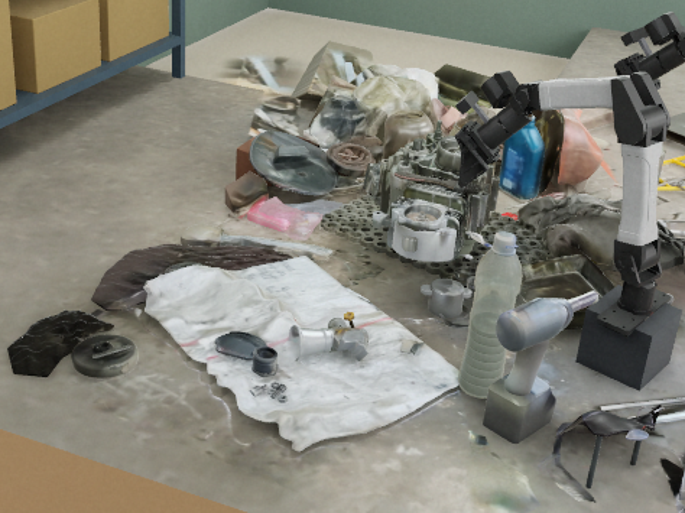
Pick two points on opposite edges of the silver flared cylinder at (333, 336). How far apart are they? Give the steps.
True span ≈ 15.9 cm
Edges: (289, 336), (368, 336)
Span in the image = 368 − 289 = 79 px
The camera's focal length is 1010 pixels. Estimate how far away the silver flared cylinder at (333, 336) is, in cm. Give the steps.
Distance from the camera = focal length × true span / span in the image = 1010 × 15.9 / 79 = 203.3 cm
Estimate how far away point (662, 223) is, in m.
2.676
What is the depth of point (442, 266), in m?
2.344
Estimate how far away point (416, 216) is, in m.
2.153
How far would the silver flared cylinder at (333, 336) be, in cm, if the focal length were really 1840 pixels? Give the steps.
Distance from the camera = focal length × true span / span in the image = 1840 × 15.9 / 79 = 370.3 cm
